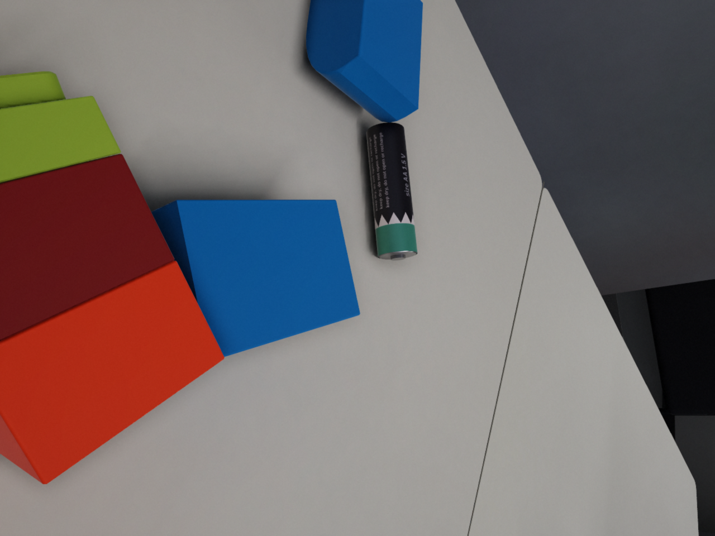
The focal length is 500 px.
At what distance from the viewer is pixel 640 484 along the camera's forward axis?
0.375 metres

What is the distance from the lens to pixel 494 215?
0.864ft

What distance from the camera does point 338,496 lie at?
0.148m

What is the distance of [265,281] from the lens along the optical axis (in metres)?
0.109

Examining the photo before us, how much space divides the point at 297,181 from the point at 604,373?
296mm

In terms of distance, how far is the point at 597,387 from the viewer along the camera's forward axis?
340mm

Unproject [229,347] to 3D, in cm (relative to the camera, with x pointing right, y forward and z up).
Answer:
(-2.5, 9.9, -1.6)

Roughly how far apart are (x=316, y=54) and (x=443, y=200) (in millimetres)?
89

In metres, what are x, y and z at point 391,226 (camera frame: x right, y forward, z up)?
(0.012, 0.174, 0.014)

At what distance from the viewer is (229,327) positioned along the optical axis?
100mm

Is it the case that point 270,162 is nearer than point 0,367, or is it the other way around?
point 0,367

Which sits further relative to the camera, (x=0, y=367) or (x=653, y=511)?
(x=653, y=511)

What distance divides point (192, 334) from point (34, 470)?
0.029 metres

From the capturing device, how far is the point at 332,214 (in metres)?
0.132

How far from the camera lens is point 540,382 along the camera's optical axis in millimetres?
271

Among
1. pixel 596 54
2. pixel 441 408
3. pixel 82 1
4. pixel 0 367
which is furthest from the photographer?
pixel 596 54

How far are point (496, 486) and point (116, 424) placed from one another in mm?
186

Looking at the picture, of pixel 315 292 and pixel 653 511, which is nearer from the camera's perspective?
pixel 315 292

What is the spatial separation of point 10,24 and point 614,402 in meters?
0.392

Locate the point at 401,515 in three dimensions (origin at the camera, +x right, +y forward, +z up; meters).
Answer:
(0.015, 0.167, -0.083)

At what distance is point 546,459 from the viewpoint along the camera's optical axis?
10.18 inches

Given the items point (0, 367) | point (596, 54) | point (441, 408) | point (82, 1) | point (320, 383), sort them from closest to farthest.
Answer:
point (0, 367)
point (82, 1)
point (320, 383)
point (441, 408)
point (596, 54)

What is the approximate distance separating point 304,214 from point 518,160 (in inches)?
8.55
